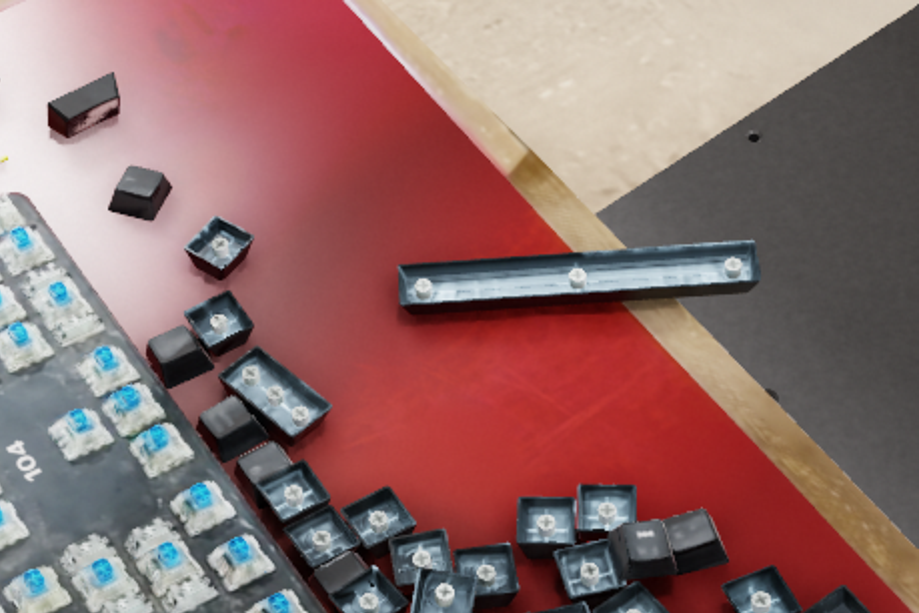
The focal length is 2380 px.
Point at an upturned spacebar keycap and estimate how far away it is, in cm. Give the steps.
Pixel: (591, 285)
Endpoints: (398, 290), (758, 266)
Span in pixels = √((758 - 398)² + (290 - 266)²) = 361 px
Actual span ≈ 12.0 cm
Distance = focal length × actual span / span in pixels = 2380 × 12.0 / 361 = 79.1 cm
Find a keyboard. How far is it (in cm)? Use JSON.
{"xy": [85, 511], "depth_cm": 73.6}
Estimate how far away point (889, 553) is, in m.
0.72
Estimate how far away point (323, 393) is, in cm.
77.8
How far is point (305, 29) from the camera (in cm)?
88.7
